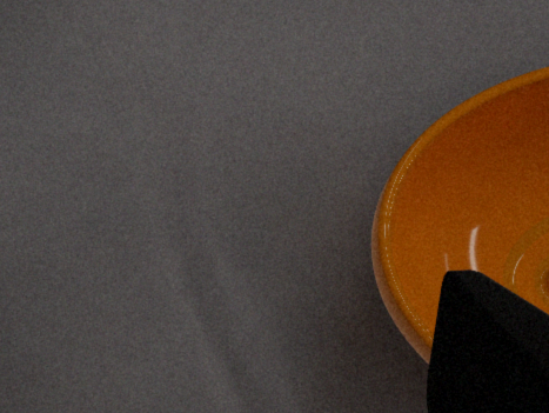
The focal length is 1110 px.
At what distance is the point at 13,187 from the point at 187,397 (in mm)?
59

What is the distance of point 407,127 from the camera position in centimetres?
25.9

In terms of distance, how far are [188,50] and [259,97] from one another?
20 mm

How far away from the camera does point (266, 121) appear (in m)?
0.254

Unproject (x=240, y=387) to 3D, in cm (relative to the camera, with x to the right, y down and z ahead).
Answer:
(-0.7, 3.9, 23.7)

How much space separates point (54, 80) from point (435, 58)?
0.293 ft

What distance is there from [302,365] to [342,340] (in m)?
0.010

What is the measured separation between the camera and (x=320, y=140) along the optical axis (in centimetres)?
25.5

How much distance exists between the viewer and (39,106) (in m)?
0.246

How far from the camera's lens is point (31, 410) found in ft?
0.750

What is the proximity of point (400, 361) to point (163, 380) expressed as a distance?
0.169ft

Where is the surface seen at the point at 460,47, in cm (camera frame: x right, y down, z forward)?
(4.4, -3.8, 26.6)

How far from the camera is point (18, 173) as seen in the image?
0.792 feet

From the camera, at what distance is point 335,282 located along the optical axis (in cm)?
24.6

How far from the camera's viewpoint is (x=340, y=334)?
24.3 cm

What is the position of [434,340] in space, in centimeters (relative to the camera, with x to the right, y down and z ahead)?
(1.4, 1.2, 9.7)

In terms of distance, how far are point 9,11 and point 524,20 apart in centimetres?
12.2

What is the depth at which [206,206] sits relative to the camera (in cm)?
24.6
